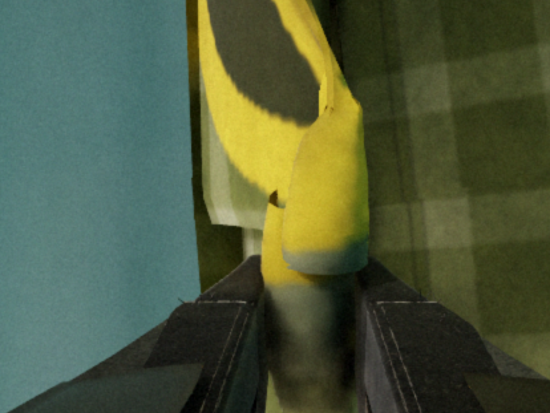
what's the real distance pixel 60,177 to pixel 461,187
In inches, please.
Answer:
About 6 inches
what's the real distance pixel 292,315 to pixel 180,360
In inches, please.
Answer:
About 1 inch
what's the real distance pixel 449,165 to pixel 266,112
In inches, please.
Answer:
About 4 inches
